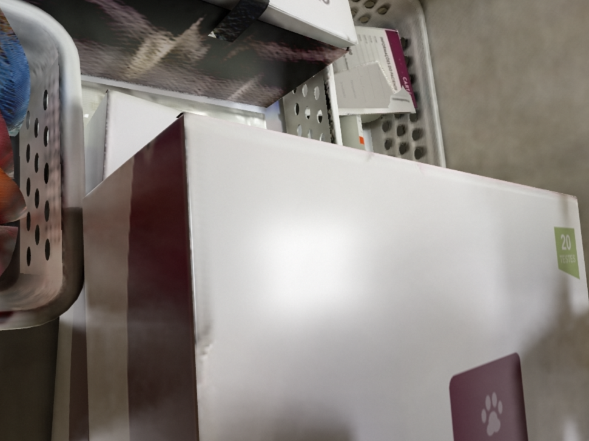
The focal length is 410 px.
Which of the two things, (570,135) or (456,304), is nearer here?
(456,304)

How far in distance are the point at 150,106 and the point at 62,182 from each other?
0.047m

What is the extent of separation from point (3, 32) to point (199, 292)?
109mm

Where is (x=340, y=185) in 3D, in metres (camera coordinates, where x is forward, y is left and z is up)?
(0.102, -0.011, 0.009)

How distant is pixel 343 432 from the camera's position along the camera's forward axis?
0.297 ft

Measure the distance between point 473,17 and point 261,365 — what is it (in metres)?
0.335

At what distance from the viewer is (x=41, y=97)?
0.614 ft

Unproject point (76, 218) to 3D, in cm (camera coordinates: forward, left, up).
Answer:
(16.2, 8.5, 0.1)

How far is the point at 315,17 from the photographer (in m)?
0.223

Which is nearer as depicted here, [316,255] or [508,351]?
[316,255]

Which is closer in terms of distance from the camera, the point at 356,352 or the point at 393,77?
the point at 356,352

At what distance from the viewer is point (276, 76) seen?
0.884 ft

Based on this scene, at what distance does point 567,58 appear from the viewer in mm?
271

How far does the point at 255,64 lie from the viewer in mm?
252

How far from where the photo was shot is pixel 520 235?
161 mm

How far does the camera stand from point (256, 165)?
87 millimetres

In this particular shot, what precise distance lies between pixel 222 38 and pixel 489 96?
0.206 meters
